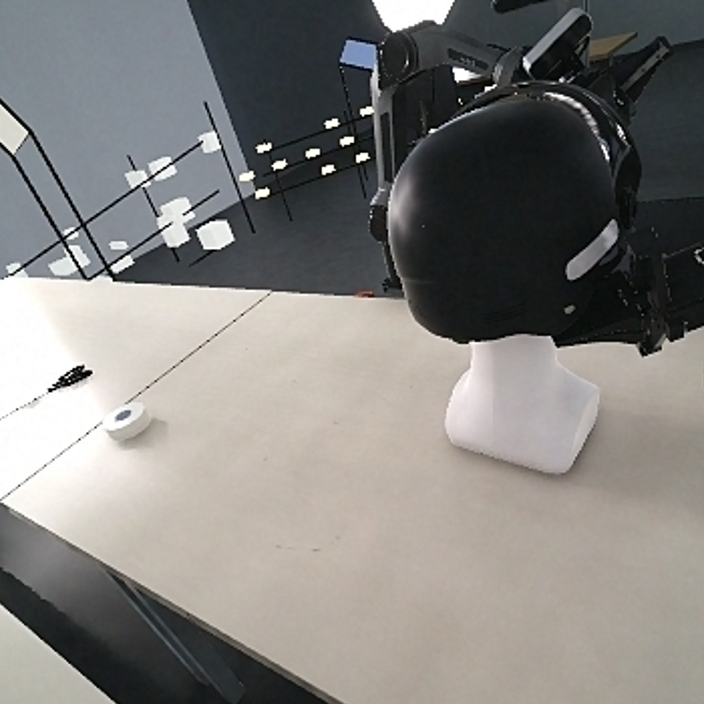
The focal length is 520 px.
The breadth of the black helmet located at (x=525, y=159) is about 213 millimetres.
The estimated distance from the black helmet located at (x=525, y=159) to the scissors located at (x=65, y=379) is 1051 millimetres.
